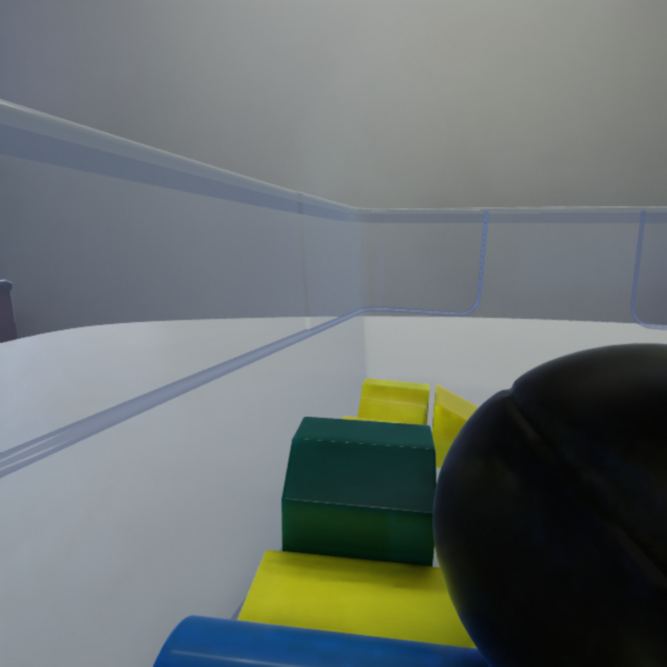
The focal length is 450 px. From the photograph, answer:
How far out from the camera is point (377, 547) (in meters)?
0.113

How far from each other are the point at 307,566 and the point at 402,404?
97 mm

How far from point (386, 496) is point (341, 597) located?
2.5 centimetres

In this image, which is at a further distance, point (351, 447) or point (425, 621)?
point (351, 447)

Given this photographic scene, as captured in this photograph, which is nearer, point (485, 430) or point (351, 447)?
point (485, 430)

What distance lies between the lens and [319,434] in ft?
0.415

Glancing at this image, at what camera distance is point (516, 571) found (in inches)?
2.02

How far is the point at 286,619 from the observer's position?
9.5 centimetres

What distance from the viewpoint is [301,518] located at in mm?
114

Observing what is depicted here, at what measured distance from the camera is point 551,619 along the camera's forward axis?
48mm

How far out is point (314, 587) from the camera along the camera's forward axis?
0.104 meters

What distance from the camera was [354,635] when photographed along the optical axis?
78 millimetres

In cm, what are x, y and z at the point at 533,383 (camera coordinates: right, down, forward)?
(2.8, 0.7, 6.4)

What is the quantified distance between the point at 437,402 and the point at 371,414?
0.029 metres

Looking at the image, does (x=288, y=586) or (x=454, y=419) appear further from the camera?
(x=454, y=419)

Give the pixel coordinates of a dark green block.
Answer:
(330,479)

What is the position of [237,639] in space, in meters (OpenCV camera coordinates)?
(-0.016, 0.050, 0.074)
